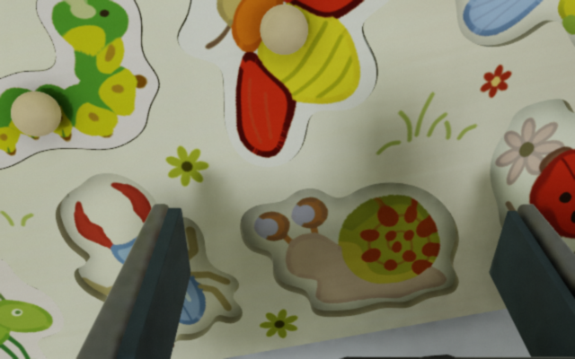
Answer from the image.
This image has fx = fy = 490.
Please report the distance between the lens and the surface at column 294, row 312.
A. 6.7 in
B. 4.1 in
A
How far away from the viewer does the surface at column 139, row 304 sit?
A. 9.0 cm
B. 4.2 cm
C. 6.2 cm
A
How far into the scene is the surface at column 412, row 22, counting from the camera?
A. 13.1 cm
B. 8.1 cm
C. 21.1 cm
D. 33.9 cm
A
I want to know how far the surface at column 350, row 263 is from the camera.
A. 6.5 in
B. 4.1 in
A
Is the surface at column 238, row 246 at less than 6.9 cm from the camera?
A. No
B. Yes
A
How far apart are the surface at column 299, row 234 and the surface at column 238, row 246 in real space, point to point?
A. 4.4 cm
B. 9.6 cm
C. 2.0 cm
C
